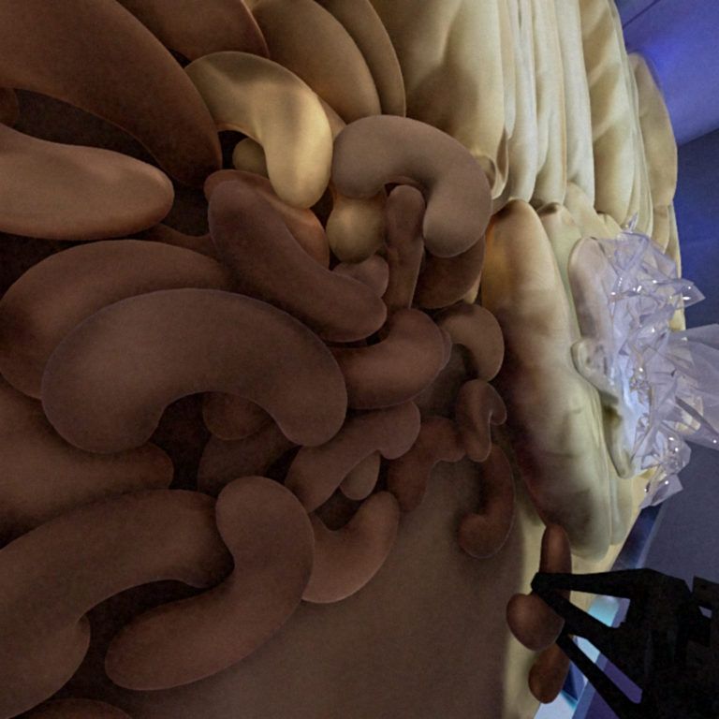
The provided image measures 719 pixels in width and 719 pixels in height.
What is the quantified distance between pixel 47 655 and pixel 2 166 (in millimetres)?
140

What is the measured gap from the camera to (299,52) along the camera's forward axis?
142 millimetres

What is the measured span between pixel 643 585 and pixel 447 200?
269mm

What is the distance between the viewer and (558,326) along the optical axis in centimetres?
23.5

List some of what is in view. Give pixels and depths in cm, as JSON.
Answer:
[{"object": "yellowish tan crescent", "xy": [272, 92], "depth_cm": 12.8}, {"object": "brown crescent", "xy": [91, 401], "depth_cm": 8.2}, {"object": "clear plastic bag", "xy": [648, 292], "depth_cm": 24.1}]

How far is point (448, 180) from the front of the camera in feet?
0.45

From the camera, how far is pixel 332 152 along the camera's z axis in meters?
0.13

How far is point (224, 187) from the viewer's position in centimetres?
10.8

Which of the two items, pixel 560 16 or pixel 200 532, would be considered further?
pixel 560 16

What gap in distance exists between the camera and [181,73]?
0.373ft

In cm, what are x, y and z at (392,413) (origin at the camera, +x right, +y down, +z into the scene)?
(1.6, 2.7, 14.3)

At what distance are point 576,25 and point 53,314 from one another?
1.870 feet

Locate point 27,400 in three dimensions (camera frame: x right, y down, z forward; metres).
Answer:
(-0.108, 0.013, 0.094)

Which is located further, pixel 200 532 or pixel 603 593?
pixel 603 593

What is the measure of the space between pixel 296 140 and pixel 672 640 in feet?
1.10

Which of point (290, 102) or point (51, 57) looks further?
point (290, 102)

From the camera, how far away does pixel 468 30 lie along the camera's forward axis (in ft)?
0.52

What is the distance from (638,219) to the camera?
482 mm
